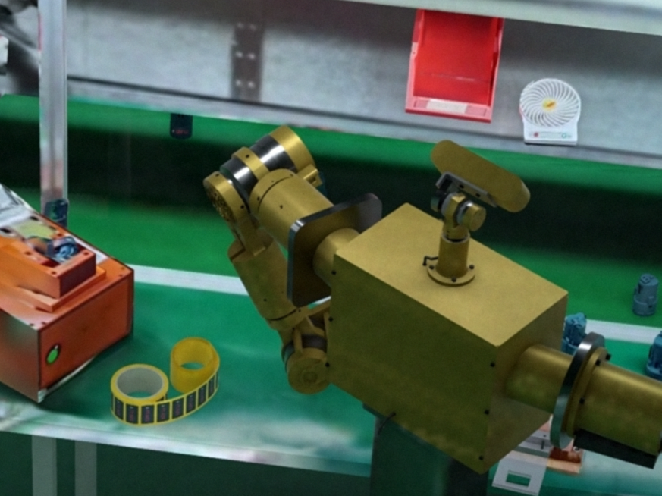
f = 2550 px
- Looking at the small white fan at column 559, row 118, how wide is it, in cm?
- Close to 10 centimetres.
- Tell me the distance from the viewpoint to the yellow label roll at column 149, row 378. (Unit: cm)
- Close to 435 centimetres.
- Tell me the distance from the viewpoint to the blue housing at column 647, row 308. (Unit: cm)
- I'd estimate 458 centimetres.
